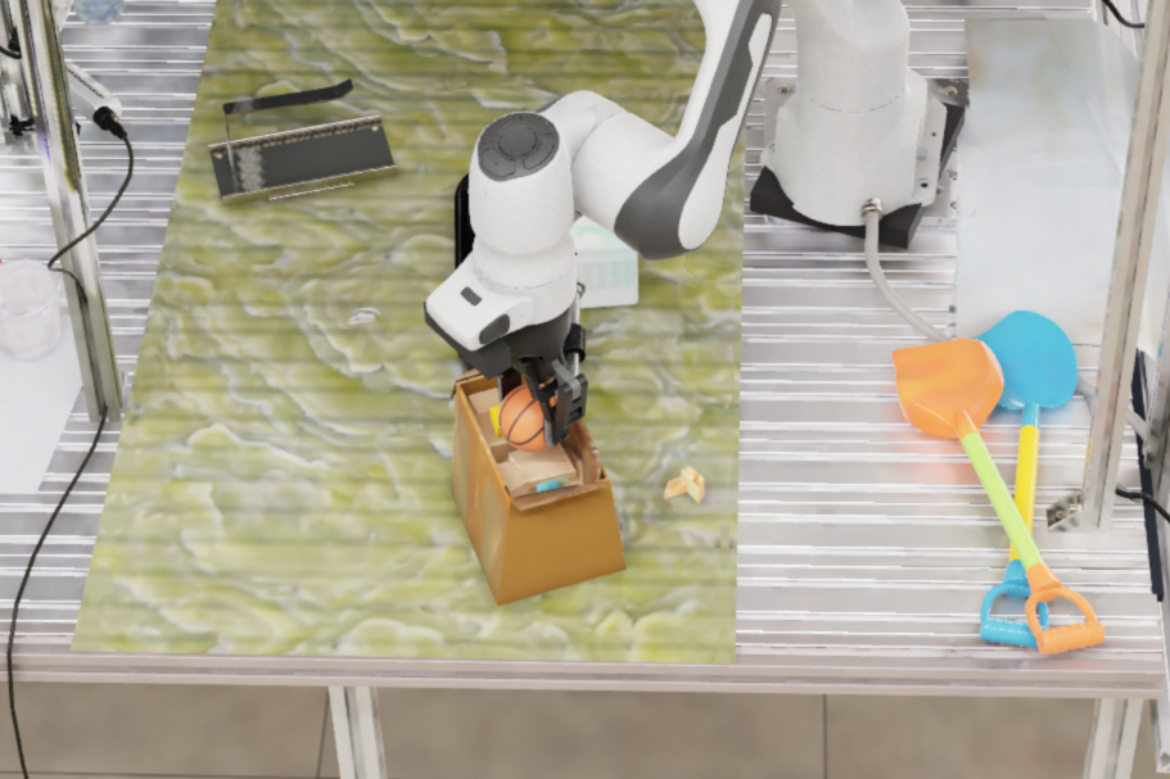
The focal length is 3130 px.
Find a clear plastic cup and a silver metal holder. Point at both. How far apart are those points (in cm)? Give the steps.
Clear plastic cup: pixel (23, 312), depth: about 317.6 cm
Silver metal holder: pixel (346, 141), depth: about 335.0 cm
Gap across the image: about 36.5 cm
Depth gap = 335.0 - 317.6 = 17.4 cm
Total distance = sqrt(gap across the image^2 + depth gap^2) = sqrt(36.5^2 + 17.4^2) = 40.4 cm
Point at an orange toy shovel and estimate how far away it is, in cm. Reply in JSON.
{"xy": [930, 374], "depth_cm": 303.9}
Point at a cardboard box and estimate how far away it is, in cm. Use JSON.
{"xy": [558, 556], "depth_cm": 288.3}
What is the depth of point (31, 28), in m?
2.730
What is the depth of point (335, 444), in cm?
305.1
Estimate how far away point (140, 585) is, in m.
2.932
